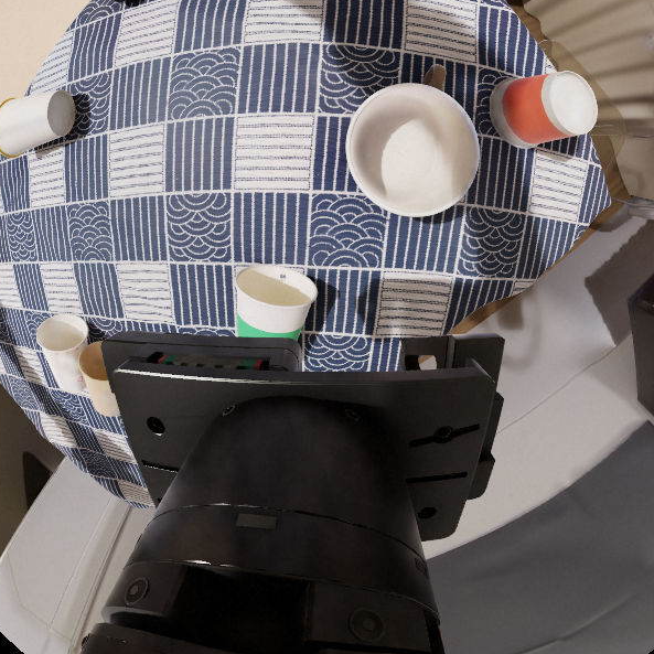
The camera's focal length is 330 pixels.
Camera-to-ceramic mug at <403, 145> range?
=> 26.2 centimeters.
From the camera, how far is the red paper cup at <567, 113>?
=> 16.8 centimeters.
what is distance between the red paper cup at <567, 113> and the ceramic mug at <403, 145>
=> 15.3 centimeters.
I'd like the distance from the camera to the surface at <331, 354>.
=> 37.0 centimeters.
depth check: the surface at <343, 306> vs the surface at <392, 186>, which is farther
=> The surface at <343, 306>.
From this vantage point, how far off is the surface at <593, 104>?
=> 15.9 centimeters.
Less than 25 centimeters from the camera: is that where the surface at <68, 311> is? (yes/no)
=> No.
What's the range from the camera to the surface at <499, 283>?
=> 32.3 centimeters.
